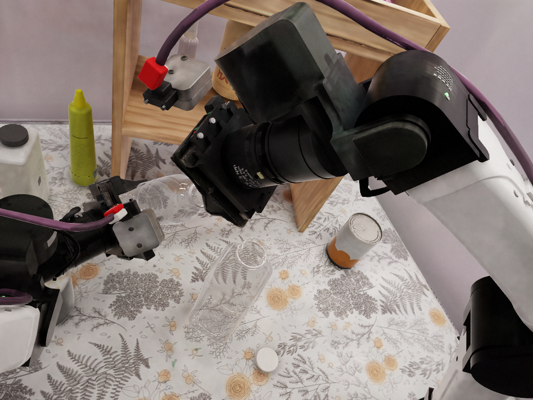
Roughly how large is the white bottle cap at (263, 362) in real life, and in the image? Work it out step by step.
Physical size ≈ 4.1 cm
Opposite edges: (257, 369), (275, 351)
Size in pixels = √((275 - 257)² + (369 - 351)²) = 25 px
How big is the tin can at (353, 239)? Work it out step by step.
Physical size ≈ 13.1 cm
Opposite edges: (330, 263), (374, 219)
Size in pixels = √((374 - 330)² + (263 - 219)²) = 62 px
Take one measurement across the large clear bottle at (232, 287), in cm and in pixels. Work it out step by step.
Physical size ≈ 7.4 cm
Opposite edges: (208, 271), (254, 302)
Size in pixels = √((254 - 208)² + (302 - 271)²) = 55 px
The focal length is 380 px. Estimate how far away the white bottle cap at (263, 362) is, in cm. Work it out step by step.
Depth = focal length × physical size / size in pixels = 380 × 4.1 / 25 = 62.3 cm
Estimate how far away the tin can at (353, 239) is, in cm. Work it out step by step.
Depth = focal length × physical size / size in pixels = 380 × 13.1 / 62 = 80.3 cm
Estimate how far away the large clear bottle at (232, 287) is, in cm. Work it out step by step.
Depth = focal length × physical size / size in pixels = 380 × 7.4 / 55 = 51.1 cm
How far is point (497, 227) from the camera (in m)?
0.255
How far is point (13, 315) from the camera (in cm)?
31.7
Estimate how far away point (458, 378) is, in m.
0.401
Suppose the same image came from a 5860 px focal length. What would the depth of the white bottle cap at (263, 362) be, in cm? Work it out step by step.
Depth = focal length × physical size / size in pixels = 5860 × 4.1 / 25 = 961.0 cm
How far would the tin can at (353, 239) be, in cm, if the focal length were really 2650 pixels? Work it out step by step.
Depth = focal length × physical size / size in pixels = 2650 × 13.1 / 62 = 559.9 cm
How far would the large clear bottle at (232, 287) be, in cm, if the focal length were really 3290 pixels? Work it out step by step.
Depth = focal length × physical size / size in pixels = 3290 × 7.4 / 55 = 442.7 cm
